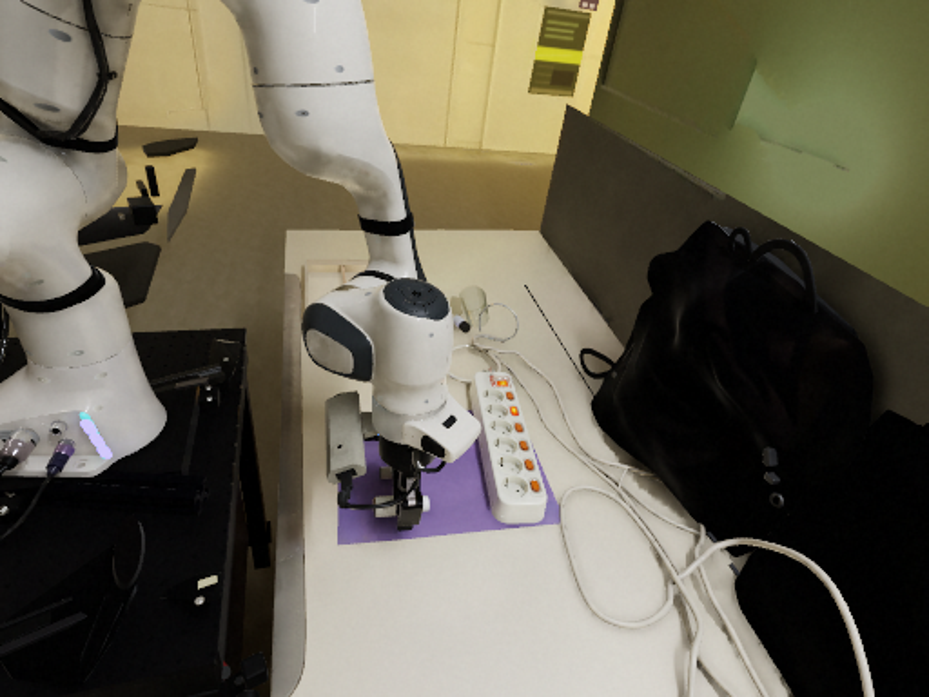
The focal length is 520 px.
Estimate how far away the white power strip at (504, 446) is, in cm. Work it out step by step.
Real size ≈ 8.3 cm
Opposite edges: (480, 451), (531, 442)
Size in the image = √((531 - 480)² + (451 - 442)²) = 52 px
Depth = focal length × real size / size in the image = 520 × 8.3 / 52 = 83.0 cm
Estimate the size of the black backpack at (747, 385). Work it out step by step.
Real size ≈ 41.4 cm
Opposite edges: (649, 285), (837, 477)
Size in the image = √((837 - 649)² + (477 - 285)²) = 269 px
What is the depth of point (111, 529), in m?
0.643
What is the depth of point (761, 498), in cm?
71.7
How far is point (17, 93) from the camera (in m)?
0.455
